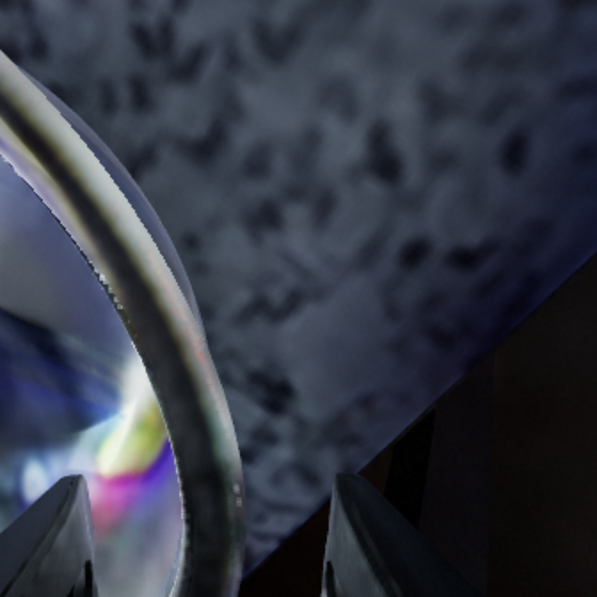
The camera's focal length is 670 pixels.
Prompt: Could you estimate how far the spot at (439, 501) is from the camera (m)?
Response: roughly 0.361 m

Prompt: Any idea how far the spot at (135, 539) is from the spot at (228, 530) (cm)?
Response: roughly 5.9 cm

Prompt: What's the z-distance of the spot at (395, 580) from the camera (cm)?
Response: roughly 6.7 cm

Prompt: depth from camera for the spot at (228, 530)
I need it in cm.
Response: roughly 8.3 cm

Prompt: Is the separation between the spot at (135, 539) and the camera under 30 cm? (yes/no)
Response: yes

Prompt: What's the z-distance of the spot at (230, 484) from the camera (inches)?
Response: roughly 3.1 in

